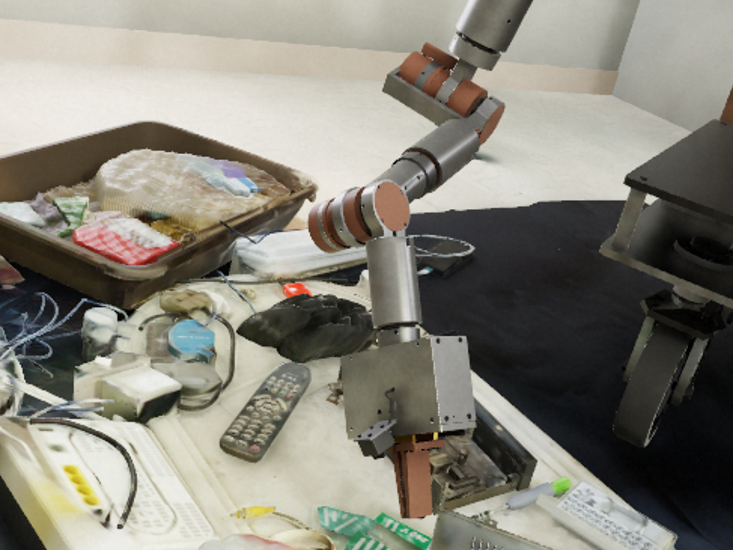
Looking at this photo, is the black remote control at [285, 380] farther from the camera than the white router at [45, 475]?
Yes
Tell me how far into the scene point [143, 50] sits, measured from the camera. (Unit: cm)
The z-distance from the camera to point [143, 50] is 233.0 cm.
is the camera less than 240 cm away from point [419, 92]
Yes
